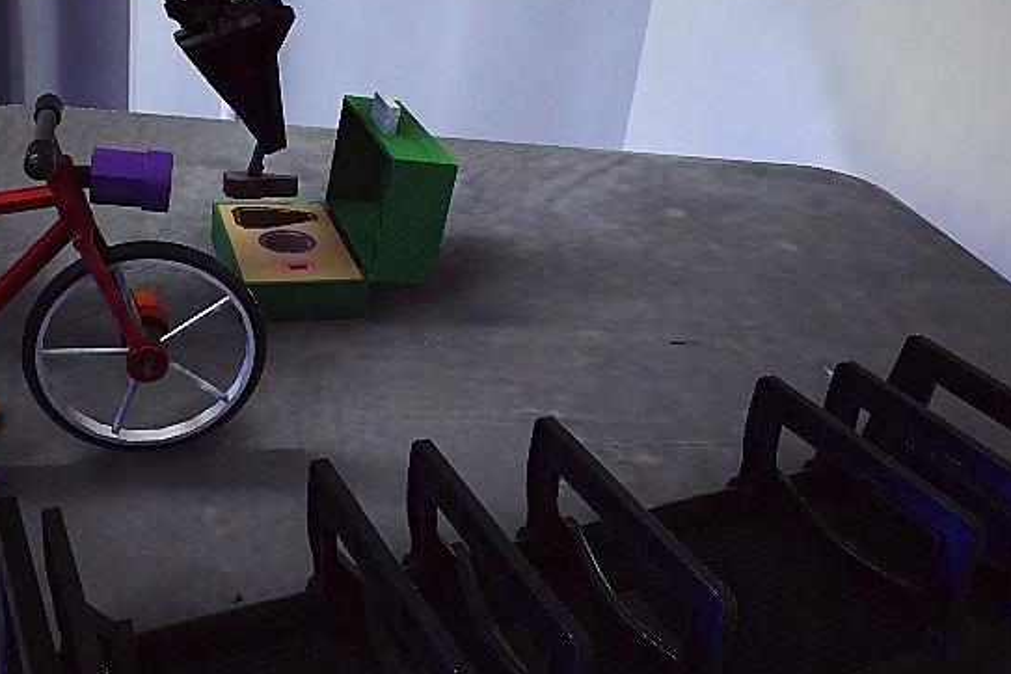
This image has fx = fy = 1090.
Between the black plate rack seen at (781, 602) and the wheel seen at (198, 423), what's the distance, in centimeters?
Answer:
24.8 centimetres
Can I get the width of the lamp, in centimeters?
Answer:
3.0 centimetres
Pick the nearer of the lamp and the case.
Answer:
the lamp
